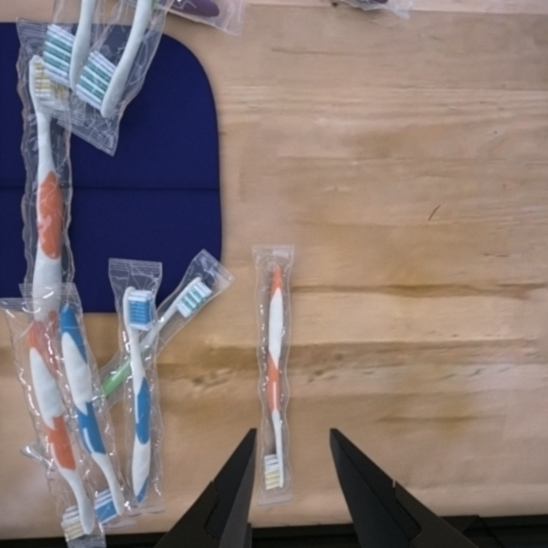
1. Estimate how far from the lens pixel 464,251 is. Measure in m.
I'd say 0.147 m.
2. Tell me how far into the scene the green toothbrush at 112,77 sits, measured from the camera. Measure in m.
It's about 0.103 m away.
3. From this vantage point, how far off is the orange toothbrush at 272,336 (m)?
It's roughly 0.132 m from the lens.
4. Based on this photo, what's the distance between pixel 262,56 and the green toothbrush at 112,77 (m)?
It's about 0.094 m.
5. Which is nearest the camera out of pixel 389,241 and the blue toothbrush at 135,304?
That's the blue toothbrush at 135,304.
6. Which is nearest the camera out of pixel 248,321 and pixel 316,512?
The nearer one is pixel 248,321.
